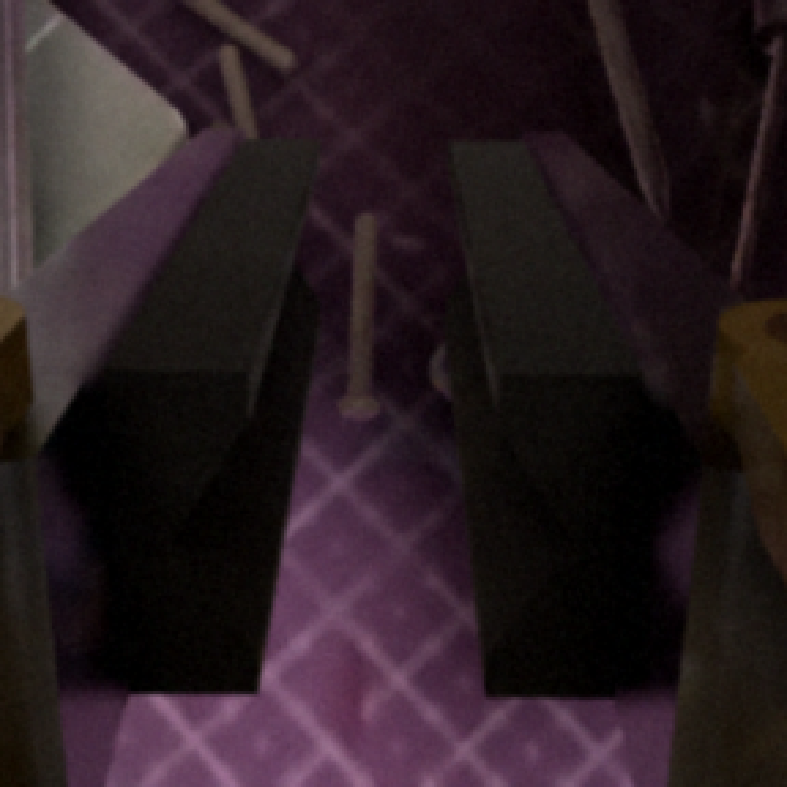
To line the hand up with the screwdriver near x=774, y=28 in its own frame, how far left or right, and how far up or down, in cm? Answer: The alignment correction needed for the screwdriver near x=774, y=28 in gripper coordinates is 4.5 cm to the right and 1.9 cm up.
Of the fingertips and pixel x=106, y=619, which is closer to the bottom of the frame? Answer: Pixel x=106, y=619 is nearer the bottom of the frame than the fingertips.
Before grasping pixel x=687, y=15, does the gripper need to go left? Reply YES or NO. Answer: NO
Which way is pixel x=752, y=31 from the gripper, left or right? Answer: I'd say right.
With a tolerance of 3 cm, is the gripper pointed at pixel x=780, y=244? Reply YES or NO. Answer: NO
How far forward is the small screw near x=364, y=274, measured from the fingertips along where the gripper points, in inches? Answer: That'd be 0.3 in.
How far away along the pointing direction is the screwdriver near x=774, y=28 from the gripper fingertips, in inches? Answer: Something like 0.9 in.
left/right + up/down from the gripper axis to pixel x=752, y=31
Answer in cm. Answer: To center pixel x=752, y=31 on the tool axis, the gripper moves 4.5 cm to the right and 1.8 cm up.
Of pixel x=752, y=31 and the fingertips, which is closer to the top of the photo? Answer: Pixel x=752, y=31 is nearer the top of the photo than the fingertips.
